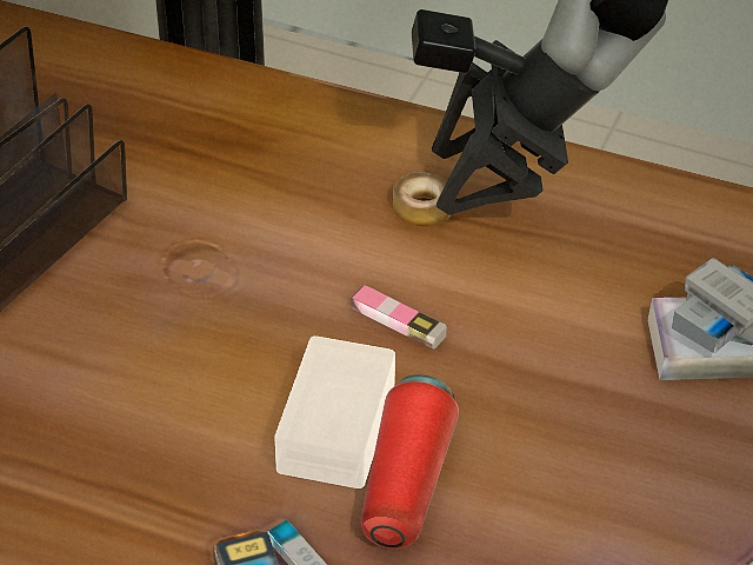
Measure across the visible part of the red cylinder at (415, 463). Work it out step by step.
Real size ~ 4.6 cm
Edges: (374, 450), (440, 472)
Size in pixels = sqrt((440 - 374)**2 + (472 - 450)**2) = 70 px
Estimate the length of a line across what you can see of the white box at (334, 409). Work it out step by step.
Real size ~ 10.4 cm
Edges: (314, 480), (354, 342)
Size in pixels = sqrt((354 - 314)**2 + (480 - 342)**2) = 144 px
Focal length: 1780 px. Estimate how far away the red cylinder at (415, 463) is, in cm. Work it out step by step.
Depth = focal length * real size / size in pixels = 1780 * 4.6 / 70 = 117.0 cm
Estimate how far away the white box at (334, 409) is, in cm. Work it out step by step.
Depth = focal length * real size / size in pixels = 1780 * 10.4 / 144 = 128.6 cm
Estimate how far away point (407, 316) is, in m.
1.292
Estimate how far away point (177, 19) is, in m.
1.703
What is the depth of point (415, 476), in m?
1.151
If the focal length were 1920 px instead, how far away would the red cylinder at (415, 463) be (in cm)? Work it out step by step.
Depth = focal length * real size / size in pixels = 1920 * 4.6 / 70 = 126.2 cm
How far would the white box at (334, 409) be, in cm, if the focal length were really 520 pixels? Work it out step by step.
Depth = focal length * real size / size in pixels = 520 * 10.4 / 144 = 37.6 cm
